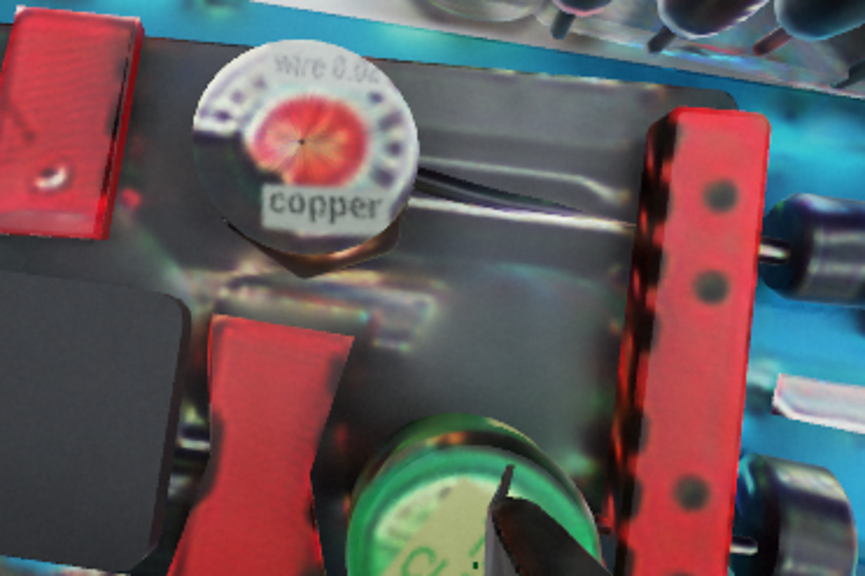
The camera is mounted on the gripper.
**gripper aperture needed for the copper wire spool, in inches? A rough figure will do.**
1 in.

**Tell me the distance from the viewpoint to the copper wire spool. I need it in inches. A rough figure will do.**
5 in.

